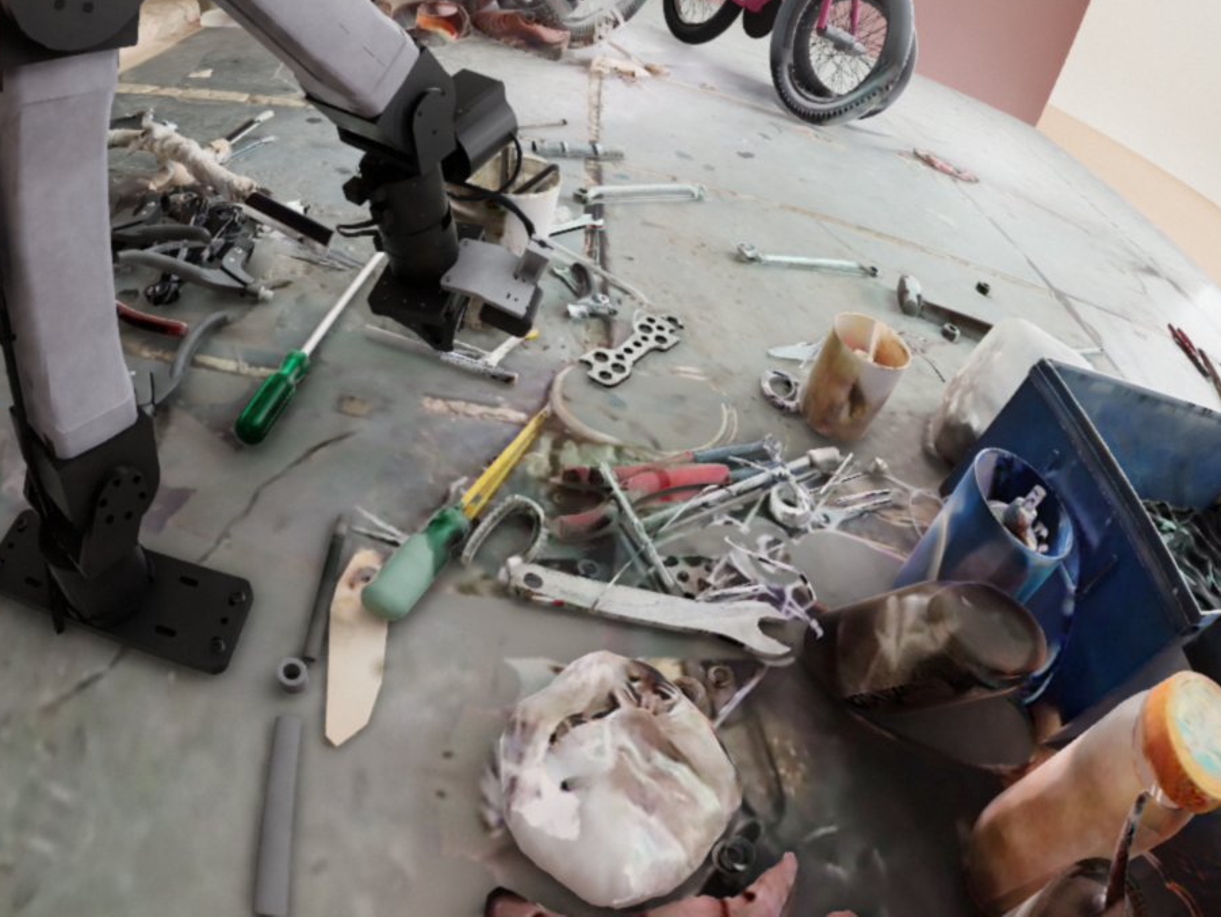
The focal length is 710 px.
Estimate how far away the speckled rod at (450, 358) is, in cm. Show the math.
Actual span ≈ 15.4 cm
Opposite edges: (364, 330), (517, 380)
Apparent span = √((517 − 364)² + (380 − 330)²) = 161 px
Depth = focal length × actual span ÷ apparent span = 710 × 15.4 ÷ 161 = 67.9 cm
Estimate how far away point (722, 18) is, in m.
1.925
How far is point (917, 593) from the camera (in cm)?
44.2
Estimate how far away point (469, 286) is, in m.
0.521
